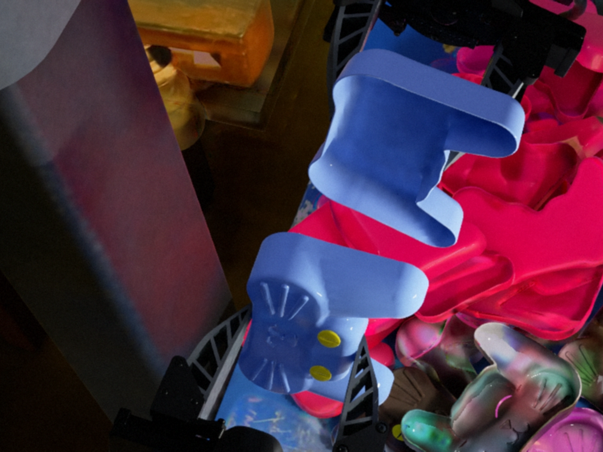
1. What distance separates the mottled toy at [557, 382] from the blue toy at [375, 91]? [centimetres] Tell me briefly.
I'd say 35.6 centimetres.
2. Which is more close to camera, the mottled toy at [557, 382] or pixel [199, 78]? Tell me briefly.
Looks like the mottled toy at [557, 382].
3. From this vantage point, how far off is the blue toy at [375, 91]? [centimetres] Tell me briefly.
Close to 49.4 centimetres.
